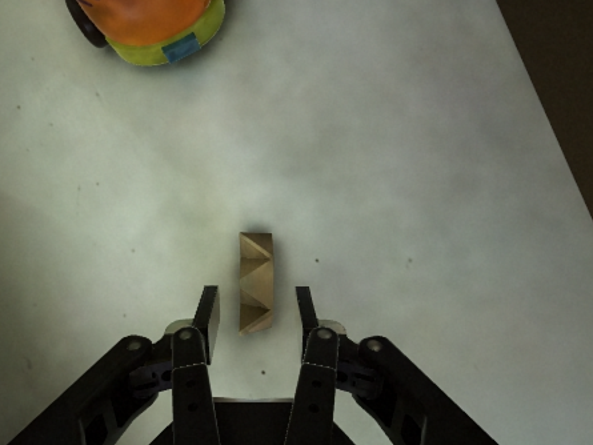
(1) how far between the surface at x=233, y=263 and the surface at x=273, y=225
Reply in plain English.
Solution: Around 0.037 metres.
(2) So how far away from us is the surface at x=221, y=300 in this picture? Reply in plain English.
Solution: That's 0.218 metres.
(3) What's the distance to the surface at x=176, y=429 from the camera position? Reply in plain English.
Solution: It's 0.081 metres away.
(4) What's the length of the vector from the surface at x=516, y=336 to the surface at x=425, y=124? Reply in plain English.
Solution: ~0.160 metres
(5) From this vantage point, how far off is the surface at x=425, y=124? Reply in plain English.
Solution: Estimated at 0.239 metres.
